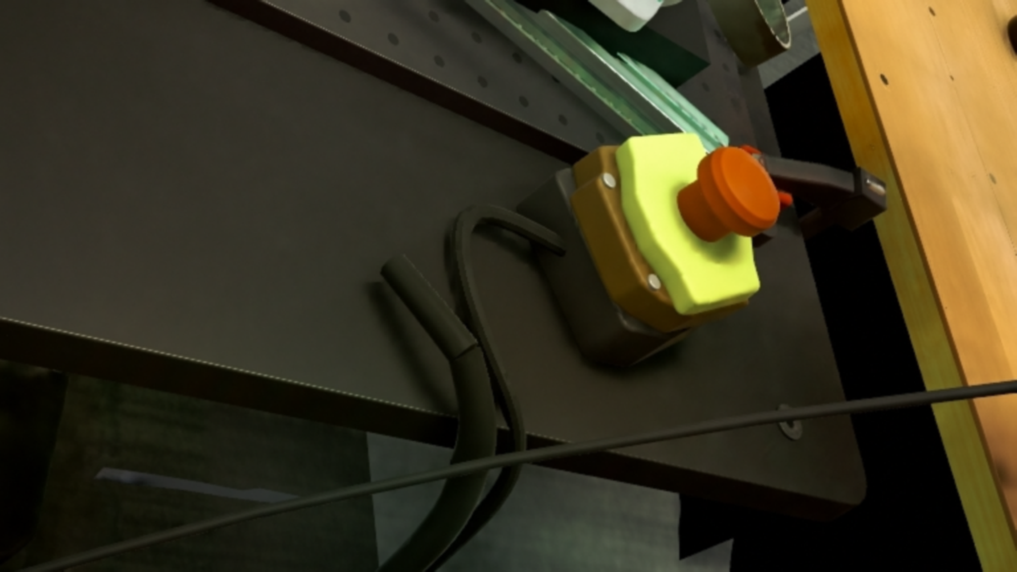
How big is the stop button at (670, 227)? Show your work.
True span: about 10.5 cm
Edge pixels: (551, 288), (770, 178)
Span in pixels = sqrt((770 - 551)^2 + (288 - 178)^2) = 245 px
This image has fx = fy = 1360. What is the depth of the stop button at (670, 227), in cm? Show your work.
Depth = focal length * true span / span in pixels = 1360 * 10.5 / 245 = 58.3 cm
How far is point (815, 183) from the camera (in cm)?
74.5
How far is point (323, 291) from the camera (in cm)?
50.0
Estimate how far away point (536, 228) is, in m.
0.581
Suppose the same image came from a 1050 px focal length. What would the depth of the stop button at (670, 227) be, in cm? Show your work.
Depth = focal length * true span / span in pixels = 1050 * 10.5 / 245 = 45.0 cm
